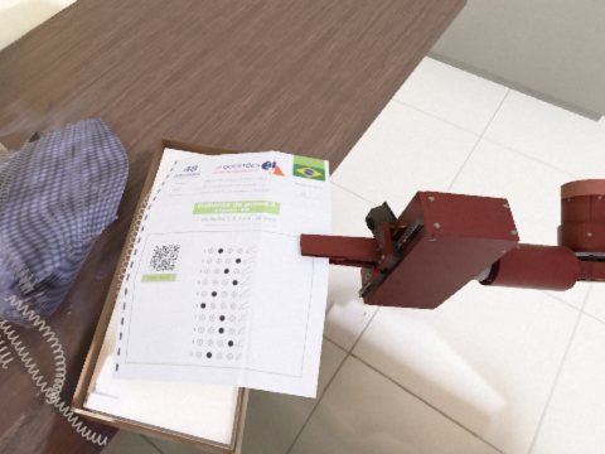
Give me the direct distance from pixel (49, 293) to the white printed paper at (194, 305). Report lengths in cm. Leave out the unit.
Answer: 16.9
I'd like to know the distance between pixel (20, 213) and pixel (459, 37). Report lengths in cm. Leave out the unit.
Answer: 184.0
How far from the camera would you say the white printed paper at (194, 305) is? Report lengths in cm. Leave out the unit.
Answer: 41.8
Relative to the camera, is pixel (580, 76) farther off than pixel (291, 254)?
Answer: Yes
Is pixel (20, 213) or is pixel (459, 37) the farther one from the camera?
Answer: pixel (459, 37)
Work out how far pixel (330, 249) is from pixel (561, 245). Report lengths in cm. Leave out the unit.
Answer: 25.4
